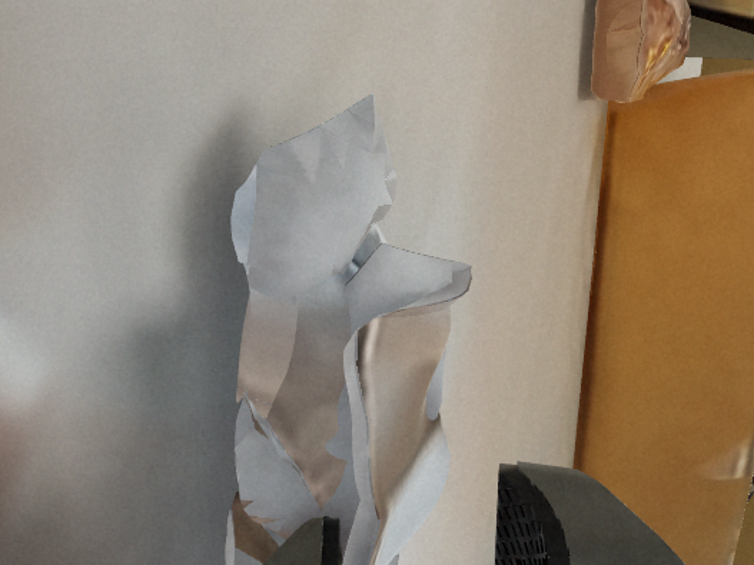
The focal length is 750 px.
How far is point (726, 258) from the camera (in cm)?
40.9
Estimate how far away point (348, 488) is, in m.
0.150
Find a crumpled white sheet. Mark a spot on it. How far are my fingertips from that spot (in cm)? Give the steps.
Where the fingertips would meet: pixel (419, 532), depth ≈ 13.0 cm
Crumpled white sheet: pixel (299, 461), depth ≈ 13.5 cm
Forward = object depth - fingertip depth = 13.5 - 13.0 = 0.5 cm
Right of the fingertips ≈ -2.2 cm
Down from the fingertips ≈ -1.1 cm
Straight-line distance = √(forward² + right² + down²) = √(0.5² + (-2.2)² + (-1.1)²) = 2.5 cm
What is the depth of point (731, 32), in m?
0.445
